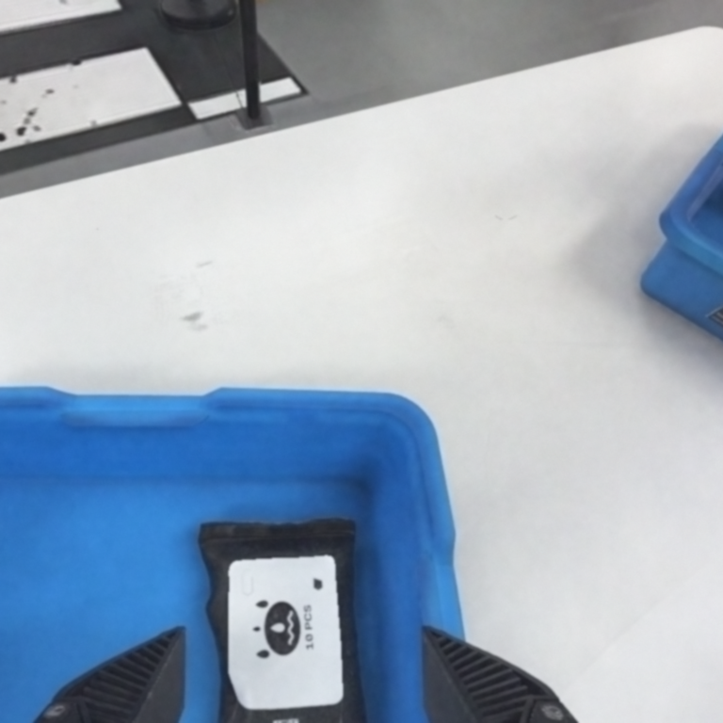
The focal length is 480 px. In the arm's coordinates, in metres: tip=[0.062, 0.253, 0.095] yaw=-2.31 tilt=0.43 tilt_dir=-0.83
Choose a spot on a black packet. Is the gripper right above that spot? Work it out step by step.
Black packet: at (266, 656)
Spot straight below the gripper: (298, 642)
Gap right in the picture ≈ -0.015 m
Gap up in the picture ≈ -0.006 m
Picture right, in the arm's axes = (cos(yaw), sin(yaw)) = (cos(-2.31), sin(-2.31)) = (-0.674, -0.739)
Picture up, in the arm's axes = (-sin(yaw), cos(yaw)) = (0.739, -0.674)
Move = gap right * picture right + gap up * picture up = -0.015 * (-0.674, -0.739) + (-0.006) * (0.739, -0.674) = (0.006, 0.015) m
Target = tip + move = (0.062, 0.253) + (0.006, 0.015) = (0.068, 0.268) m
Length of the move = sqrt(0.006^2 + 0.015^2) = 0.016 m
Lined up (within 0.02 m)? 0.016 < 0.02, so yes
